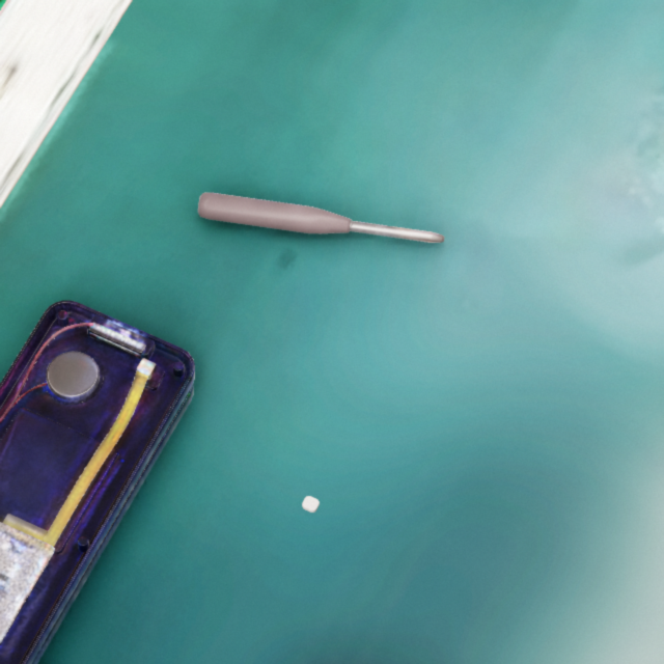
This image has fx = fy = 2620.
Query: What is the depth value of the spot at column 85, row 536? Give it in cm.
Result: 83.2 cm
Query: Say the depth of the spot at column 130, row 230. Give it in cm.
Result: 90.9 cm
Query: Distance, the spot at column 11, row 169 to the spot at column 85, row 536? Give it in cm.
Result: 15.3 cm
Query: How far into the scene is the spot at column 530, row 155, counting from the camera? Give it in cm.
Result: 93.0 cm
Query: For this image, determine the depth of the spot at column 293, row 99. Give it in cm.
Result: 93.8 cm
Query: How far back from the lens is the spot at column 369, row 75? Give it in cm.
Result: 94.4 cm
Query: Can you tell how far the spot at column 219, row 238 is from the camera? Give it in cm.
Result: 90.9 cm
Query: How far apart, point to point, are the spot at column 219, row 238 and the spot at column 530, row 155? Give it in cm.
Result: 11.6 cm
